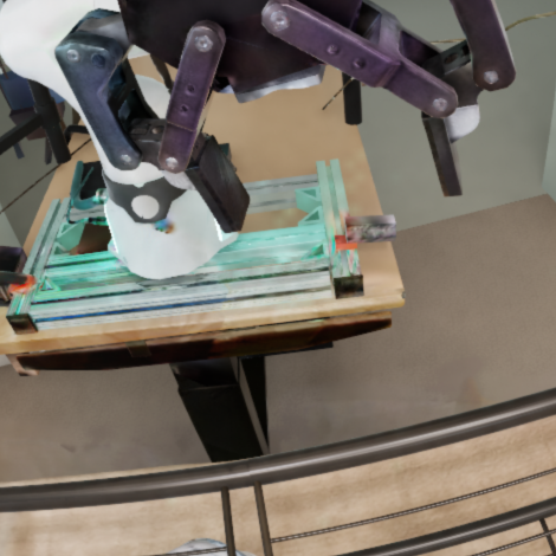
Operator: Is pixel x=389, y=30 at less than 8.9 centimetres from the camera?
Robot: No.
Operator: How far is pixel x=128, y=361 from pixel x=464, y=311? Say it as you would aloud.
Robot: One hundred sixteen centimetres.
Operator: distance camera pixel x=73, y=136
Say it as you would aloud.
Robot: One hundred twenty-five centimetres.
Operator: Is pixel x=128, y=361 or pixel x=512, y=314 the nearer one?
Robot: Pixel x=128, y=361.
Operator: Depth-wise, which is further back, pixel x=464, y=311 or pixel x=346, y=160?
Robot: Pixel x=464, y=311.
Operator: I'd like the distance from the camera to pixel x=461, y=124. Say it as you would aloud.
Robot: Nineteen centimetres.
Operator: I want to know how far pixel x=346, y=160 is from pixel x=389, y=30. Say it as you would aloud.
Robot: Eighty-six centimetres.
